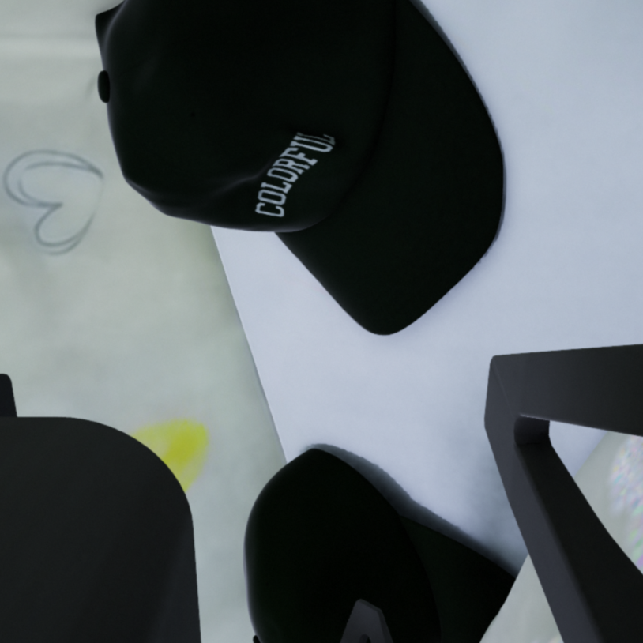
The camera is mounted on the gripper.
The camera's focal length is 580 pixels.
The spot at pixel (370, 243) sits 0.339 m from the camera.
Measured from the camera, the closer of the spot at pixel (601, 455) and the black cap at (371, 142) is the spot at pixel (601, 455).
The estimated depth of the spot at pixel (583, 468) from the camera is 0.270 m.
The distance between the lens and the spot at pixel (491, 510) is 0.374 m.
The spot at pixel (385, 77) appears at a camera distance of 0.291 m.
